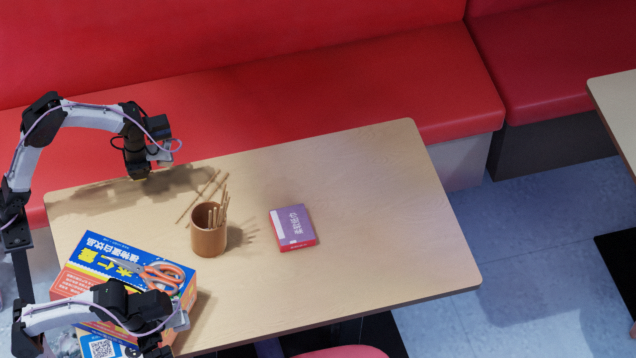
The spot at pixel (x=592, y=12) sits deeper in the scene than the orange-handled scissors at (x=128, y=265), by 1.24 m.
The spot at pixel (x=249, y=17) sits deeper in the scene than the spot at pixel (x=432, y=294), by 0.68 m.
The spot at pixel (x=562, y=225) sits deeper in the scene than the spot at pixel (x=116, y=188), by 0.91 m.
